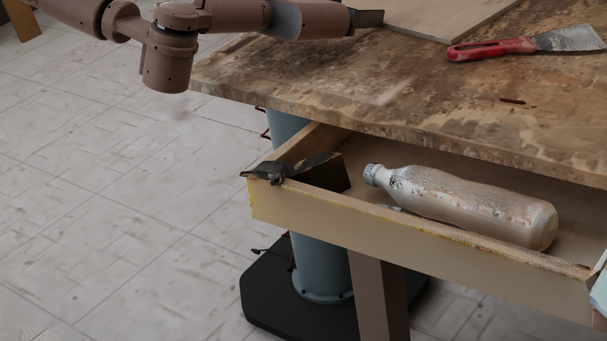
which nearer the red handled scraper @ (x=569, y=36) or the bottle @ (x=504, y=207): bottle
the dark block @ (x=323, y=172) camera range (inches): 36.8
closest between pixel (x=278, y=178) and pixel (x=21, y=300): pixel (x=278, y=178)
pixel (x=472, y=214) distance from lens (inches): 32.4
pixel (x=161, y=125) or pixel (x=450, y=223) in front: pixel (x=450, y=223)
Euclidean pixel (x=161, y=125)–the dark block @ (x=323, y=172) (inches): 79.8
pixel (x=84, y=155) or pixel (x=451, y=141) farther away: pixel (x=84, y=155)
